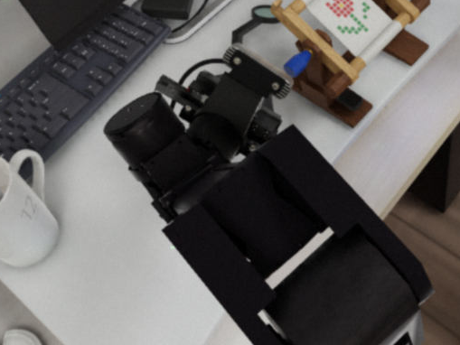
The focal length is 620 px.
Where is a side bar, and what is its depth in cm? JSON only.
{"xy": [297, 29], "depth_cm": 71.7}
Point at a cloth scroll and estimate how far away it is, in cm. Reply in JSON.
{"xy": [335, 4], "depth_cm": 74.7}
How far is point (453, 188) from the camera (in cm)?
150.1
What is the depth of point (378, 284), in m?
0.294
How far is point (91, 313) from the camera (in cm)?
66.5
